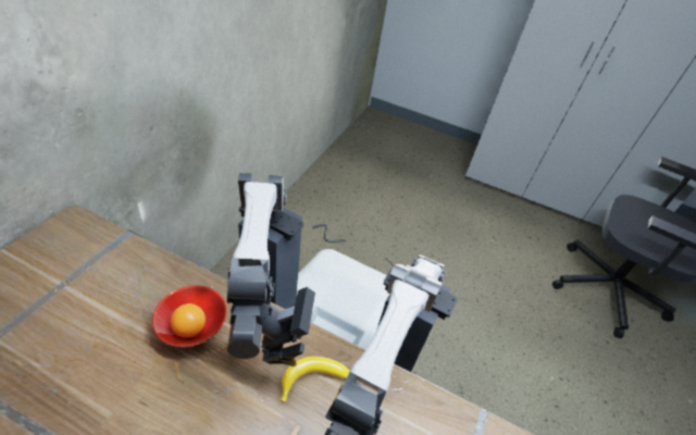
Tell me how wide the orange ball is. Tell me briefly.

Somewhere near 0.074 m.

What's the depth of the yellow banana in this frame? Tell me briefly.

It's about 0.979 m away.

